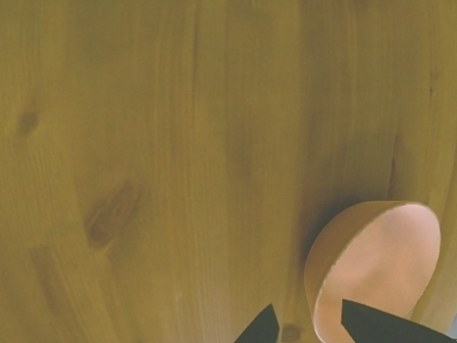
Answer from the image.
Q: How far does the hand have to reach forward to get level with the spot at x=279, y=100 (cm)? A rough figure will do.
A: Around 3 cm forward.
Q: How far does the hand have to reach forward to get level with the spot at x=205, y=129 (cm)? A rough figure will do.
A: Around 2 cm forward.
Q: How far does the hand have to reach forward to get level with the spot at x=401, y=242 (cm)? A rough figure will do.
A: Around 9 cm forward.
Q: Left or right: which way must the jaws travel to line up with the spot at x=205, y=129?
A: It's left for the spot at x=205, y=129.
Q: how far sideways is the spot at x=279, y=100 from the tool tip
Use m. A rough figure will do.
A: 0.01 m left, more or less.
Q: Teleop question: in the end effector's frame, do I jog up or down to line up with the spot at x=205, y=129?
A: Shift up.
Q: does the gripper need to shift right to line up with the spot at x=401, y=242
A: Yes
